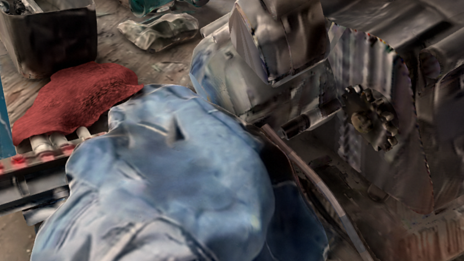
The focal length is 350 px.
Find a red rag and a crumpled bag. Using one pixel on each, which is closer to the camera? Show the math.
Red rag: pixel (51, 106), depth ≈ 40.4 cm
Crumpled bag: pixel (180, 28), depth ≈ 58.7 cm
Depths: 40.4 < 58.7
Closer: red rag
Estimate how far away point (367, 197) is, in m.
0.399
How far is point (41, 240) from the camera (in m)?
0.280
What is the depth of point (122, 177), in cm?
28.1
